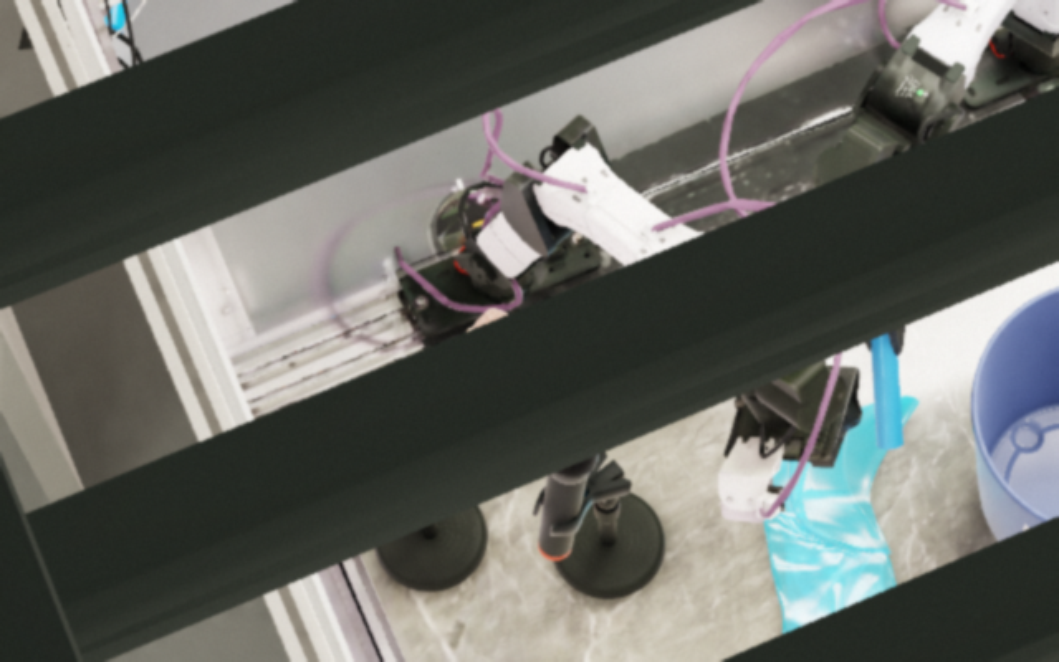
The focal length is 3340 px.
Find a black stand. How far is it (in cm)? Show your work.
Position in the image: (601, 566)
Endpoints: (576, 590), (639, 496)
Span in the image = √((639 - 576)² + (590 - 496)²) = 113 px
Real span ≈ 11.4 cm
Depth = focal length × real span / span in the image = 3340 × 11.4 / 113 = 337.0 cm
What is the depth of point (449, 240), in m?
3.46
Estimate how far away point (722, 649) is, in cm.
328.1
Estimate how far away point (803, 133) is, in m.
3.47
